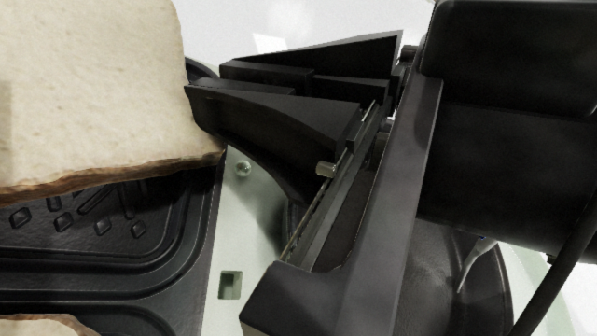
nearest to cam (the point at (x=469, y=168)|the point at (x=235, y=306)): point at (x=469, y=168)
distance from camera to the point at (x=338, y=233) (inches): 2.2
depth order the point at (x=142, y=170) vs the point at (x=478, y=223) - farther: point at (x=142, y=170)
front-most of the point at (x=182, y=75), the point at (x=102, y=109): point at (x=102, y=109)
